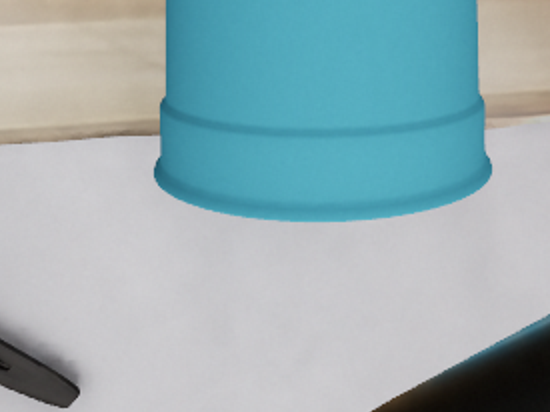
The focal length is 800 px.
distance camera the spot at pixel (413, 373)
Roughly is fine. Around 25 centimeters.
distance camera the black utensil seen at (13, 363)
Roughly is fine. Around 23 centimeters.
distance camera the spot at pixel (147, 341)
Roughly is fine. Around 24 centimeters.
distance camera the spot at pixel (27, 47)
Roughly is fine. Around 20 centimeters.
distance camera the spot at pixel (21, 333)
Roughly is fine. Around 24 centimeters.
